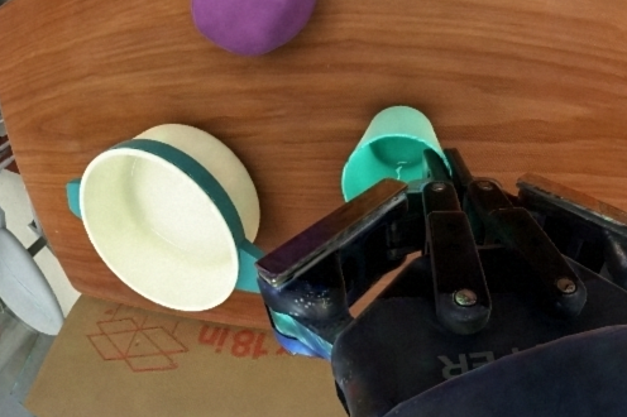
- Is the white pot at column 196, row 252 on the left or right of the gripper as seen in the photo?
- left
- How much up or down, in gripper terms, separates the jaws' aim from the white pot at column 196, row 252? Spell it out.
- ten centimetres down
